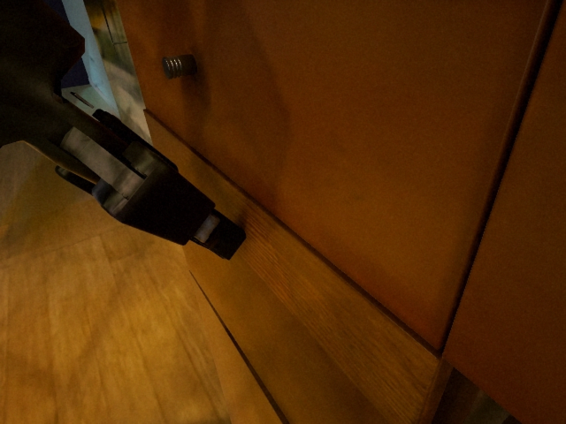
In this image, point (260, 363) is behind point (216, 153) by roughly 9.7 cm.
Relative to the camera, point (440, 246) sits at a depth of 9.1 cm.
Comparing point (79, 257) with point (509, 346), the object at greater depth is point (79, 257).
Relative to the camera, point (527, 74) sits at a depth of 6.2 cm.
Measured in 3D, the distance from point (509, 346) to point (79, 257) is 194.2 cm.
